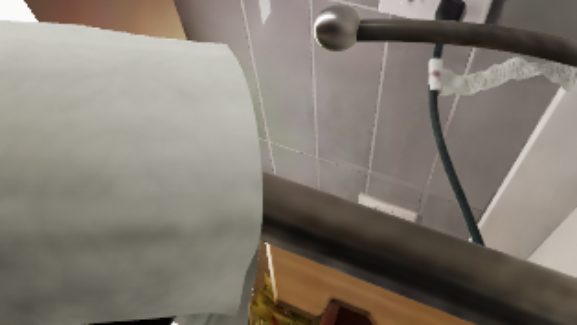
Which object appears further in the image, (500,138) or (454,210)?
(454,210)

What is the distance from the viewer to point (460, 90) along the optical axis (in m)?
0.544

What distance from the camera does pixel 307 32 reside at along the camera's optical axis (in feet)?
2.454

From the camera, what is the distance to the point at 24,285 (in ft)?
0.501

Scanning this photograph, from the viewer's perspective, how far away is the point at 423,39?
20.8 centimetres

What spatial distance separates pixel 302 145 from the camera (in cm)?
104.6

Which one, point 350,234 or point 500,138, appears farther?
point 500,138

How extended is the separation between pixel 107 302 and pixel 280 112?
32.10 inches

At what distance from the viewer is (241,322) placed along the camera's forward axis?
1.487 m

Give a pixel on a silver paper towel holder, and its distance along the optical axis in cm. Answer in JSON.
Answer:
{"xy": [350, 230], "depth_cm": 18.7}

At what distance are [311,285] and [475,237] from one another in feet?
0.863

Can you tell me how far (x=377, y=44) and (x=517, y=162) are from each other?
0.275 metres

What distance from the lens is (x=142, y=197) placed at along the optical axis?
154 mm

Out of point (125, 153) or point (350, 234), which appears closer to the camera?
point (125, 153)

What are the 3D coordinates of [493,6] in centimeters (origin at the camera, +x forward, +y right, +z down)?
(59.6, 21.7, -16.8)

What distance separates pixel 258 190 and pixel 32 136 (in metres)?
0.067

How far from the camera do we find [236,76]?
7.37 inches

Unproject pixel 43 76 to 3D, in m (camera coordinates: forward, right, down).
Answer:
(0.164, -0.077, -0.027)
